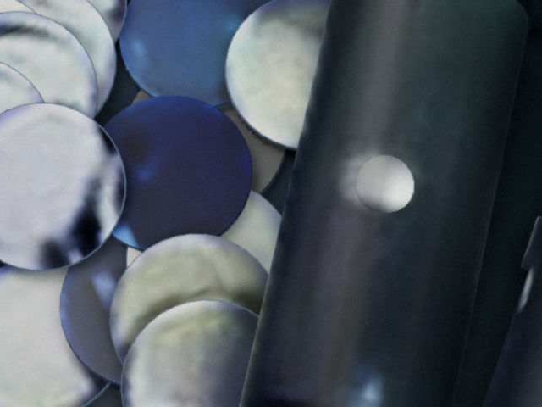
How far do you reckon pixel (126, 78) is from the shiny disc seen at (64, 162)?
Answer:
approx. 3.4 cm
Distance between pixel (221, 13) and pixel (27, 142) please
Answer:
approx. 6.1 cm
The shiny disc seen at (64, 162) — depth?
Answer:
approx. 55.7 cm
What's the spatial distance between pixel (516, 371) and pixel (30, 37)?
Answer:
approx. 15.0 cm
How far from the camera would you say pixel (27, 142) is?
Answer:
approx. 55.8 cm
